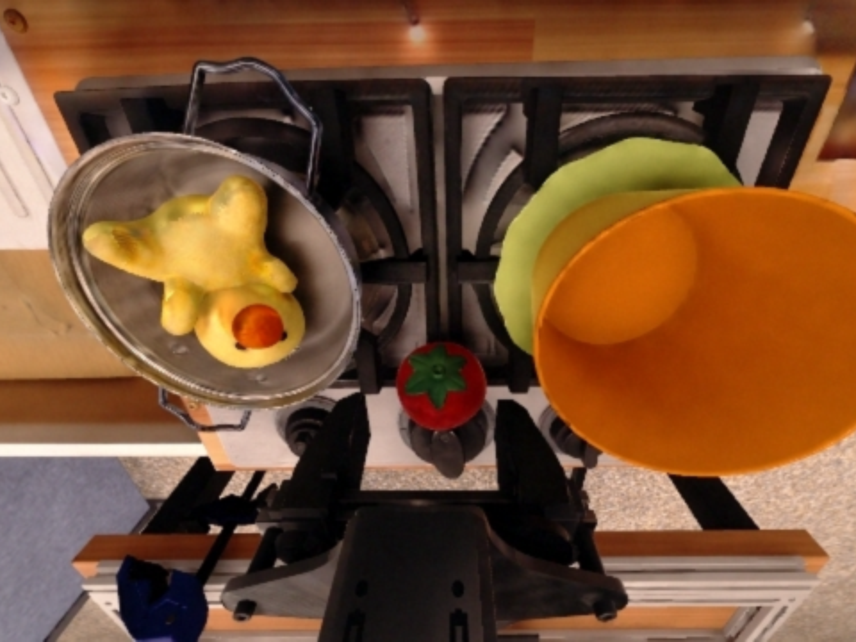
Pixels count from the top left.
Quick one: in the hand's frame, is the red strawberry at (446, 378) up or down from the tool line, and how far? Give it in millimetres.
up 13 millimetres
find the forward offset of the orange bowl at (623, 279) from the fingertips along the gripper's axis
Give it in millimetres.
20 millimetres
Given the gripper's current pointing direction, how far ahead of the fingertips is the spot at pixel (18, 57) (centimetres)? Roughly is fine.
6 centimetres
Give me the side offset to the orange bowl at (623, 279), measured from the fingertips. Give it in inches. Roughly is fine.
right 3 inches
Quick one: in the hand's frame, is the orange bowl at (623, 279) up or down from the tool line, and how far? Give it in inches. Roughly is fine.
up 2 inches
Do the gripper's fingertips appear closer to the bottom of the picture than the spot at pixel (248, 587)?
no
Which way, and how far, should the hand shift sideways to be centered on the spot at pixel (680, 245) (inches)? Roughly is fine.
right 4 inches
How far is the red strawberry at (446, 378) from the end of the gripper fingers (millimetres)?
18 millimetres
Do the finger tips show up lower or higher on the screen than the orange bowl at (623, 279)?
lower
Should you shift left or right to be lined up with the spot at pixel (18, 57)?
left
